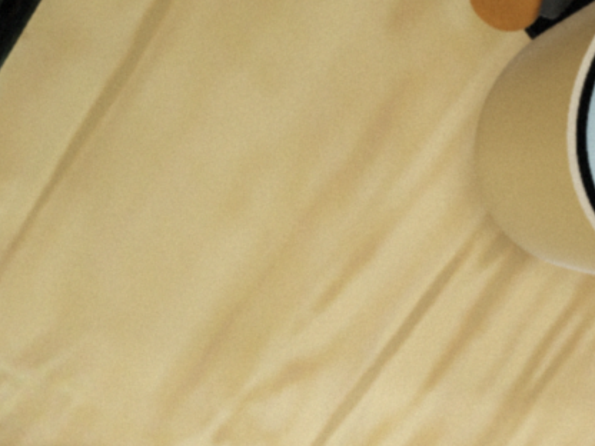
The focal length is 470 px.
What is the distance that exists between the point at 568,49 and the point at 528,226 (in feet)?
0.153

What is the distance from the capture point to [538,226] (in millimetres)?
137

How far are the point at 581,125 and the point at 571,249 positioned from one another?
0.114 ft

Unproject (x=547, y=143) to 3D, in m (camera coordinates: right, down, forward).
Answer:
(0.057, -0.018, 0.120)

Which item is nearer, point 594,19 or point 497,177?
point 594,19

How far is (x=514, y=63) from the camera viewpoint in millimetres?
153

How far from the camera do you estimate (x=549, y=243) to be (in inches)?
5.50

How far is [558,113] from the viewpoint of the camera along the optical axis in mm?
116

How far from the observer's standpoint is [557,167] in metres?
0.118

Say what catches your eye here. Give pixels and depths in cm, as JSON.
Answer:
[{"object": "tape core", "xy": [544, 166], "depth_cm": 12.3}]

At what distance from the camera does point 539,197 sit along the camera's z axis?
129 millimetres

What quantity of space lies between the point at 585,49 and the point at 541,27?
0.057 meters

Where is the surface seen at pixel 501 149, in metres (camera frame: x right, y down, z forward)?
(0.056, -0.020, 0.142)

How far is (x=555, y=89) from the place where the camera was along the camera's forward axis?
0.391ft

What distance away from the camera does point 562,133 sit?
0.114 m
